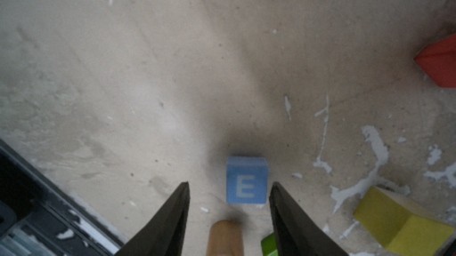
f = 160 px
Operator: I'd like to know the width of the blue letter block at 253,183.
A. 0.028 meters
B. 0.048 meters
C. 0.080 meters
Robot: A
